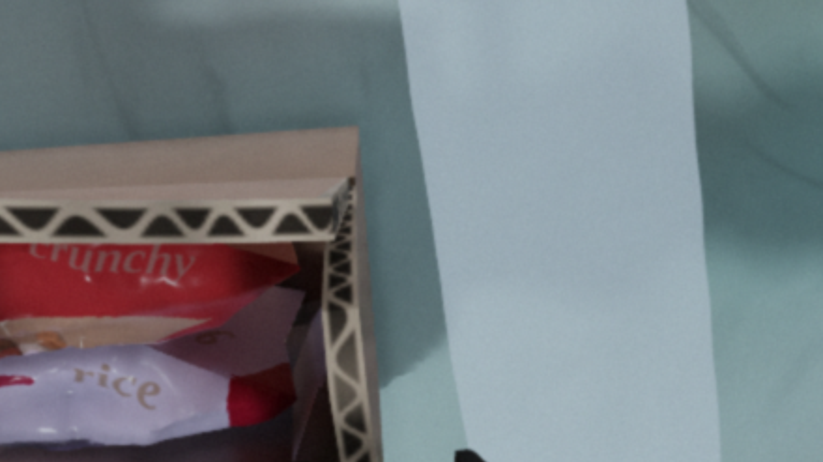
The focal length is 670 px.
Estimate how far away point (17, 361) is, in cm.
16.3
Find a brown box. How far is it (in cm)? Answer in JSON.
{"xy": [328, 210], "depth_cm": 5.7}
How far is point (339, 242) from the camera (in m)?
0.079
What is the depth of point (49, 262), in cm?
14.3
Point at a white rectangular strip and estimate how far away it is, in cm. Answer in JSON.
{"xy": [580, 315], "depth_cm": 26.6}
